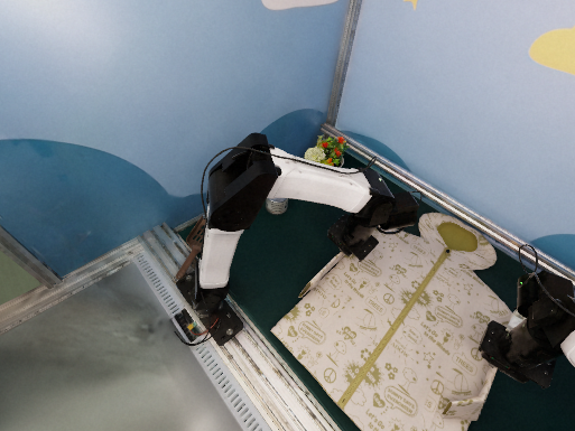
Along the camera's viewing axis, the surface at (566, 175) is 67 cm out.
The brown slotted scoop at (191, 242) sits 81 cm from the camera.
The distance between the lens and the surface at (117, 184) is 68 cm.
